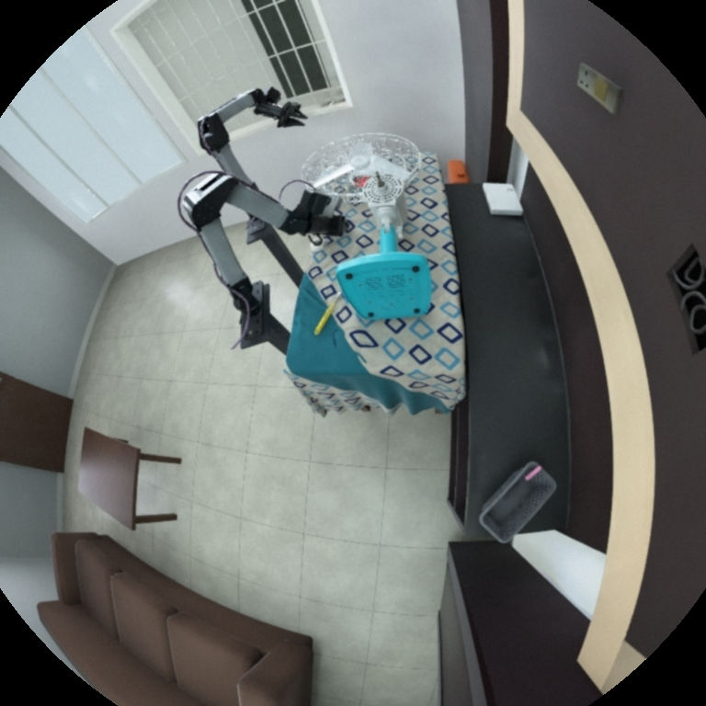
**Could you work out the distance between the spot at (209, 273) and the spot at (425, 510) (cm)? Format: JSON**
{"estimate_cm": 229.5}

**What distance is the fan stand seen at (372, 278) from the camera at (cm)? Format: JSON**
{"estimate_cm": 58.7}

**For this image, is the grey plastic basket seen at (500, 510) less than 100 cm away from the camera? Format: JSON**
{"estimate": true}

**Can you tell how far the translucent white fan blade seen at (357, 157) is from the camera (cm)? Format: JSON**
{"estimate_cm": 93.3}

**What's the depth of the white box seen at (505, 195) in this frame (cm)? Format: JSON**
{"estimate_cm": 91.0}

